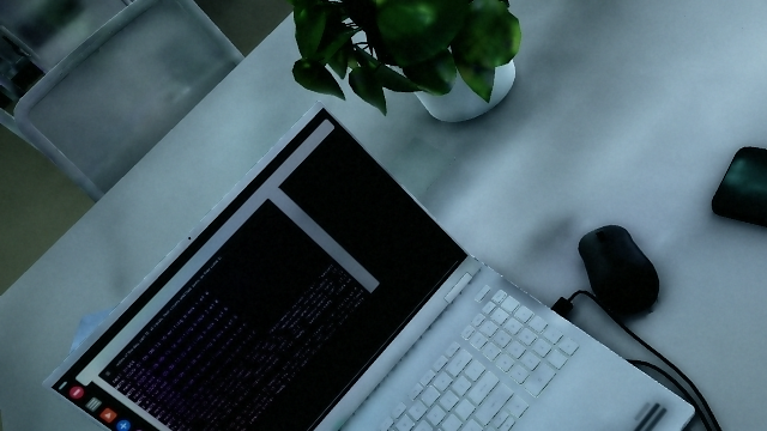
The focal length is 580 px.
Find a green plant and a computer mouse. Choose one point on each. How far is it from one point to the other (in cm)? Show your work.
Green plant: pixel (436, 56), depth ≈ 60.4 cm
Computer mouse: pixel (626, 280), depth ≈ 52.6 cm
Difference in the image plane ≈ 27.8 cm
Depth difference = 60.4 − 52.6 = 7.8 cm
Straight-line distance = √(difference in the image plane² + depth difference²) = √(27.8² + 7.8²) = 28.9 cm
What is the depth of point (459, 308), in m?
0.605
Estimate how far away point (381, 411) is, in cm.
58.0
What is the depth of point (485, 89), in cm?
67.0
